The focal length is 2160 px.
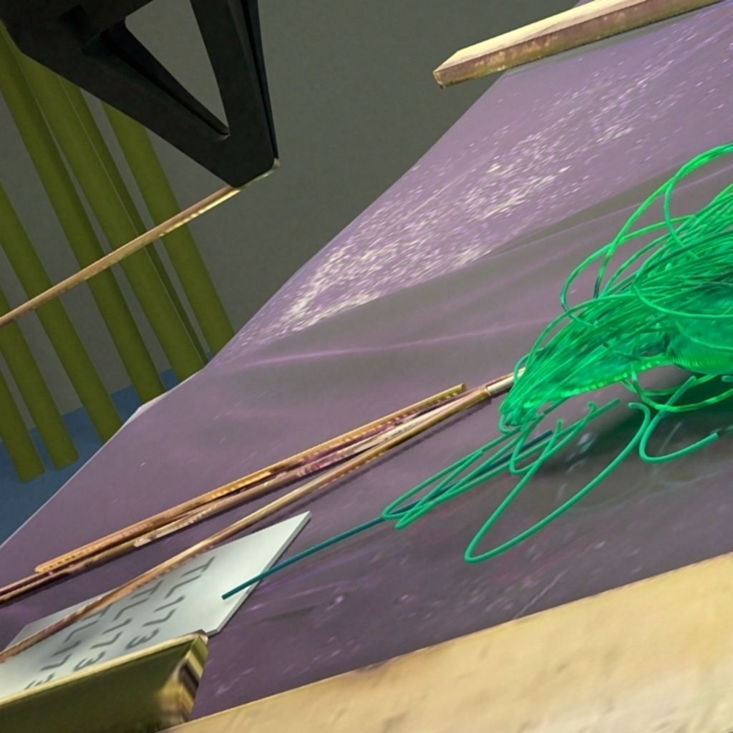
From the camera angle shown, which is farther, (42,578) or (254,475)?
(42,578)

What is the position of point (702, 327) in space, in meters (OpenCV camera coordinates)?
(0.081, -0.009, 0.523)

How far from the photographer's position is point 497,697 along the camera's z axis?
1.312 ft

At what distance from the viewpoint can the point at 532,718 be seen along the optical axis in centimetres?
38.5

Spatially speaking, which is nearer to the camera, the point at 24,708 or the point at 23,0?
the point at 24,708

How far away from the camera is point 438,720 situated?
40.5cm

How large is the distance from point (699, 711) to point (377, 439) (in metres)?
0.33

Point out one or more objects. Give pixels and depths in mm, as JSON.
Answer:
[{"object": "thin bamboo stick", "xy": [188, 216], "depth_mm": 644}, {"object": "green cord coil", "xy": [671, 299], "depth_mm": 522}, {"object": "wooden stick", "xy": [587, 24], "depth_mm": 1204}]

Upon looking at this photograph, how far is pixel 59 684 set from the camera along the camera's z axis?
50.3cm

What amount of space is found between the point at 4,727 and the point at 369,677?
0.11 meters

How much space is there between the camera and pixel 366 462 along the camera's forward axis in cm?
66.6

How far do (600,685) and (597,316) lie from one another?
0.602 feet

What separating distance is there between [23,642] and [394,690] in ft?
0.93

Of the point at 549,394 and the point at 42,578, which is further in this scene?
the point at 42,578

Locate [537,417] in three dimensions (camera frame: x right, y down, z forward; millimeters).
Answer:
(46, 14, 581)

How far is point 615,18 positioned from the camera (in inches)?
46.36

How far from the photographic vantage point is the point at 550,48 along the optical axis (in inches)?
49.14

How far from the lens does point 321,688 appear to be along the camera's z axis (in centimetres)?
44.9
